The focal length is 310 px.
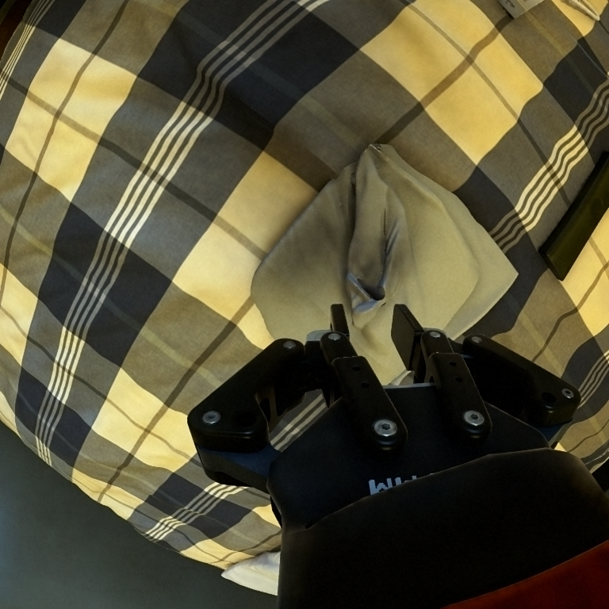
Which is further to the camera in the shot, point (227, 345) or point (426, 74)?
point (227, 345)

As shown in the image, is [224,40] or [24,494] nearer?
[224,40]

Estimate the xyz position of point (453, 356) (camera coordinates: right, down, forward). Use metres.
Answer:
(0.053, 0.018, 0.098)

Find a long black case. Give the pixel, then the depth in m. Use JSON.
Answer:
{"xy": [597, 199], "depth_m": 0.231}

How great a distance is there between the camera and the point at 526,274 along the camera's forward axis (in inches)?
11.30

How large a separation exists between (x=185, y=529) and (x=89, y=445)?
0.296 metres

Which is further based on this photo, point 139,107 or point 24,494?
point 24,494

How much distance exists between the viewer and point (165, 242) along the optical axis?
0.914 ft

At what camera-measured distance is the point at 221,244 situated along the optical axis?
0.283m

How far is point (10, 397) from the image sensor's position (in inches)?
14.31

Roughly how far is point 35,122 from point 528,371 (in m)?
0.482

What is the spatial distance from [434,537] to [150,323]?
1.126ft

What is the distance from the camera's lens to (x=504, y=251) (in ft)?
0.926

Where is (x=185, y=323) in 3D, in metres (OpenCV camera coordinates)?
(-0.129, 0.021, 0.314)

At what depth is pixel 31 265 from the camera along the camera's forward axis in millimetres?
285

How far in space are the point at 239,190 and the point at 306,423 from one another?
282 millimetres

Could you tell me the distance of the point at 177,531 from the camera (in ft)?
1.675

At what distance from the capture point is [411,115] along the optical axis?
0.228 m
